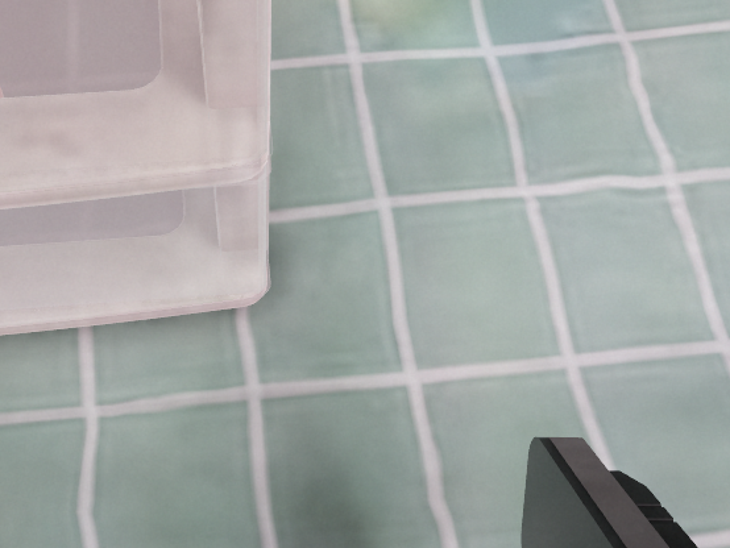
Query: Say the depth of the spot at <235, 373>.
Result: roughly 23.8 centimeters
Query: Identify the one closer to the camera: the spot at <392, 532> or the spot at <584, 299>.
Result: the spot at <392, 532>
Query: Tell me how far into the scene the spot at <334, 183> sits, measured from the camera.
Result: roughly 26.4 centimeters
Query: In this picture, how far from the camera is the spot at <501, 262>?
Result: roughly 25.9 centimeters
Query: What is the true 3D distance from the spot at <334, 183> to the spot at <392, 532>?
Result: roughly 9.4 centimeters
Query: What's the length of the vector from the spot at <501, 262> to the spot at <463, 194>?
Result: roughly 2.2 centimeters
